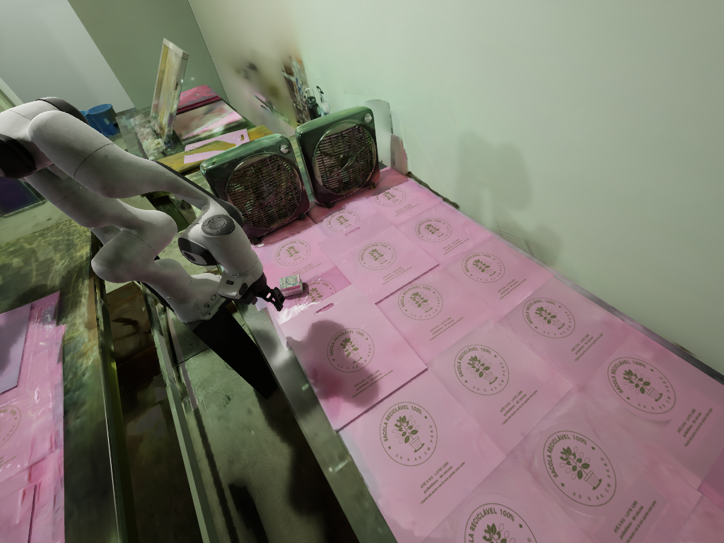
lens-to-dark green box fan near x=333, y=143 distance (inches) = 51
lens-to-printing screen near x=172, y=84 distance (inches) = 77
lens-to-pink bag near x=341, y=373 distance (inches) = 36
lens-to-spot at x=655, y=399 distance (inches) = 32
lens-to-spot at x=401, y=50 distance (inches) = 46
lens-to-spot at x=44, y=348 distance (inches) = 43
